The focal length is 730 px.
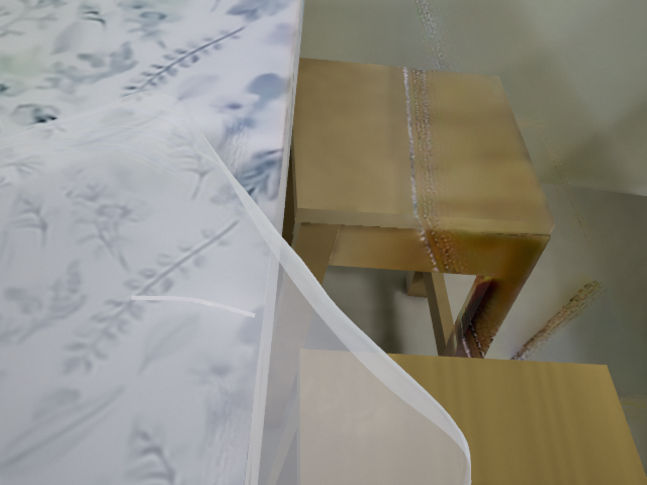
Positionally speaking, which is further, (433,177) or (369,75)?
(369,75)

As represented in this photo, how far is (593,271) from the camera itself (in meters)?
1.437

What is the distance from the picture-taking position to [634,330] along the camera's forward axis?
4.422 feet

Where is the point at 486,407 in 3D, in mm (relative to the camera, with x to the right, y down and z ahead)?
(146, 148, 650)

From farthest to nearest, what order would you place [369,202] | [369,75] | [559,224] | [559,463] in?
[559,224]
[369,75]
[369,202]
[559,463]

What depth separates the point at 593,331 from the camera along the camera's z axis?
1332 mm

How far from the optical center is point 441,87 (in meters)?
0.977

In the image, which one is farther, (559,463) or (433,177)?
(433,177)

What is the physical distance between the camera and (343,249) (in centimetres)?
84.3

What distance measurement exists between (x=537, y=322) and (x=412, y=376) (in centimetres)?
73.5

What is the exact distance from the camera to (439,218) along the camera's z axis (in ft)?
2.656

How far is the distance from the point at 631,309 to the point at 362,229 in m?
0.794

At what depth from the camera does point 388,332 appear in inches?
49.77

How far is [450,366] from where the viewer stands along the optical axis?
0.674 meters

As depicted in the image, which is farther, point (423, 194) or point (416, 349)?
point (416, 349)

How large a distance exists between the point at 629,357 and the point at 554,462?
767 millimetres

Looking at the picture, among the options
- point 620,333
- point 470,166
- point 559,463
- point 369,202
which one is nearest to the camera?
point 559,463

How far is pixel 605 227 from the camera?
5.015 ft

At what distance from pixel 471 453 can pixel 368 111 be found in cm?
46.2

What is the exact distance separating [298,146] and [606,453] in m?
0.461

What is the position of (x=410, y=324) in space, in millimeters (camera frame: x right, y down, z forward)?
(155, 146, 1283)

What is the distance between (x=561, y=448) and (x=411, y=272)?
0.681 meters

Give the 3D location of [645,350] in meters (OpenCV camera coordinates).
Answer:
(0.586, 0.196, 1.321)
